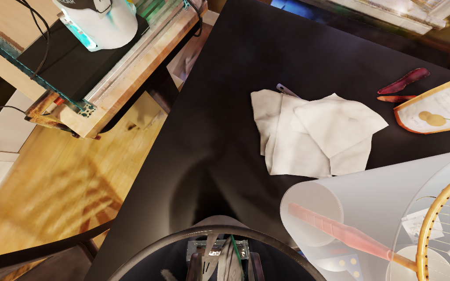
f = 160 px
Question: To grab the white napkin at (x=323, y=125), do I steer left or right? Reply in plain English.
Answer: Going by the photo, right.

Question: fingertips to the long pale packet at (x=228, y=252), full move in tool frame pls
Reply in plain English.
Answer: Using the gripper's own axes, the move from the fingertips to the long pale packet at (x=228, y=252) is 0.3 inches right, 7.5 inches down and 7.1 inches forward.

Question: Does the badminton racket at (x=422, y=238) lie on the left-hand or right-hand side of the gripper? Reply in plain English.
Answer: Right, as far as I can tell.

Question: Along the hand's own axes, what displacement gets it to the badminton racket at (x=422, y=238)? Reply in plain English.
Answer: You'd move 7.9 inches right, 1.0 inches down and 1.8 inches forward.

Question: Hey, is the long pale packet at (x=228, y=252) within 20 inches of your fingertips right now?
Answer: Yes

